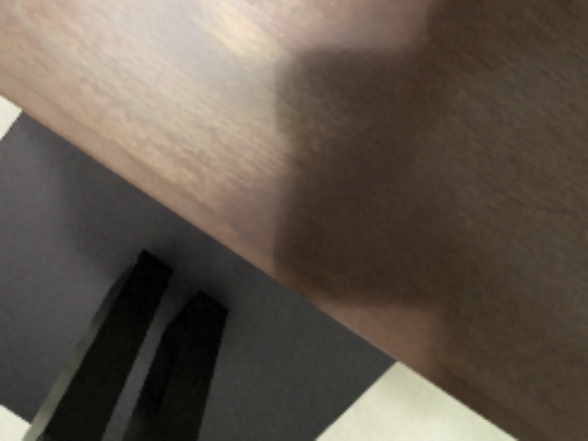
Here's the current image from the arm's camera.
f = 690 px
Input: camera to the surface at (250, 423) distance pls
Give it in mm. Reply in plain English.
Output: The camera is separated from the surface at (250, 423) by 1041 mm.
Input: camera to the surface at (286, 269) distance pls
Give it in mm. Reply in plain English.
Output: The camera is separated from the surface at (286, 269) by 207 mm.
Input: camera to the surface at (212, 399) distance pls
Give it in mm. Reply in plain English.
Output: The camera is separated from the surface at (212, 399) by 1027 mm.
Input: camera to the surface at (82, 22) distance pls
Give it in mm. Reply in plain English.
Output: The camera is separated from the surface at (82, 22) by 179 mm.
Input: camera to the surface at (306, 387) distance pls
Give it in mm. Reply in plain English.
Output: The camera is separated from the surface at (306, 387) by 1012 mm.
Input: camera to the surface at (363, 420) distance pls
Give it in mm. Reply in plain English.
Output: The camera is separated from the surface at (363, 420) by 1336 mm.
